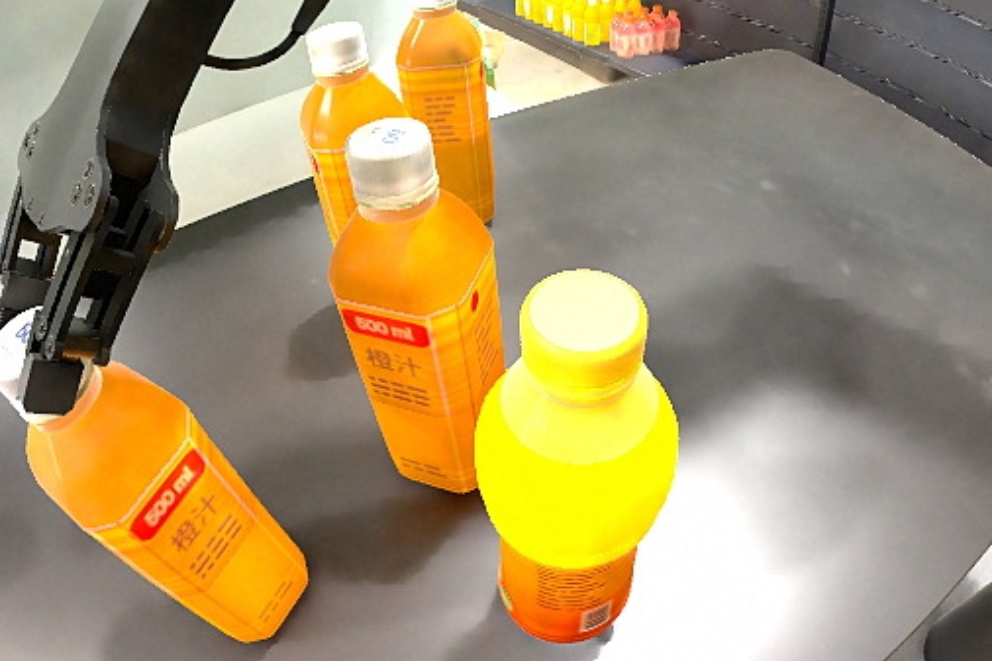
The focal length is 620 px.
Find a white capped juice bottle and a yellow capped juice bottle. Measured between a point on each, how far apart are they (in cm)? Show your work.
White capped juice bottle: pixel (430, 336), depth: about 24.3 cm
Yellow capped juice bottle: pixel (542, 467), depth: about 16.1 cm
Difference across the image: about 4.9 cm
Depth difference = 24.3 - 16.1 = 8.2 cm
Straight-line distance = sqrt(difference across the image^2 + depth difference^2) = sqrt(4.9^2 + 8.2^2) = 9.6 cm
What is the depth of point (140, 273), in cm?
14.7
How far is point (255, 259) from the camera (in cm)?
51.2
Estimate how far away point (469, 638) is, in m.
0.283
